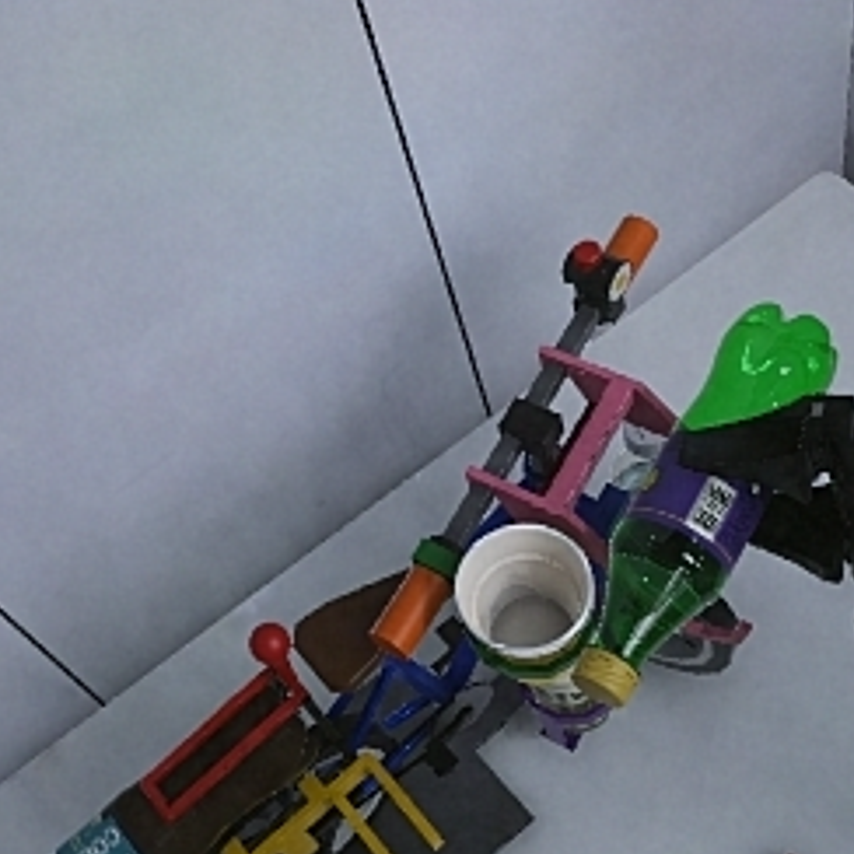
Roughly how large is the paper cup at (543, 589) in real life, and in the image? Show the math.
Actual size ~ 7.4 cm
Edge pixels: (455, 589), (594, 589)
Size in pixels = 594 - 455 = 139 px
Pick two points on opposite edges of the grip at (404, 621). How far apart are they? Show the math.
Actual size ~ 5.0 cm
Edge pixels: (386, 650), (435, 574)
Size in pixels = sqrt((435 - 386)**2 + (650 - 574)**2) = 90 px
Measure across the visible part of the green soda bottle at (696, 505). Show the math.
Actual size ~ 24.0 cm
Edge pixels: (595, 699), (797, 315)
Size in pixels = sqrt((797 - 595)**2 + (699 - 315)**2) = 434 px
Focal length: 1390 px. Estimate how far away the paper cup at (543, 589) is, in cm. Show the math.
Distance from the camera = focal length * actual size / size in pixels = 1390 * 7.4 / 139 = 74.0 cm
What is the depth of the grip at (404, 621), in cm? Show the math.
Distance from the camera = focal length * actual size / size in pixels = 1390 * 5.0 / 90 = 77.2 cm
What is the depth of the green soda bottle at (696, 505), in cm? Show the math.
Distance from the camera = focal length * actual size / size in pixels = 1390 * 24.0 / 434 = 76.9 cm
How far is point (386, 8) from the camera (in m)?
0.830
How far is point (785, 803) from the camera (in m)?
0.957
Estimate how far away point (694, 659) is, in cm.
96.6
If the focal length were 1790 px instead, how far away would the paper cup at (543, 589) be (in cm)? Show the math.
Distance from the camera = focal length * actual size / size in pixels = 1790 * 7.4 / 139 = 95.3 cm
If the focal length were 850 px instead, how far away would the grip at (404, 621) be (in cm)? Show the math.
Distance from the camera = focal length * actual size / size in pixels = 850 * 5.0 / 90 = 47.2 cm
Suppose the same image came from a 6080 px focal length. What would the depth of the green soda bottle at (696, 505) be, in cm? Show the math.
Distance from the camera = focal length * actual size / size in pixels = 6080 * 24.0 / 434 = 336.2 cm
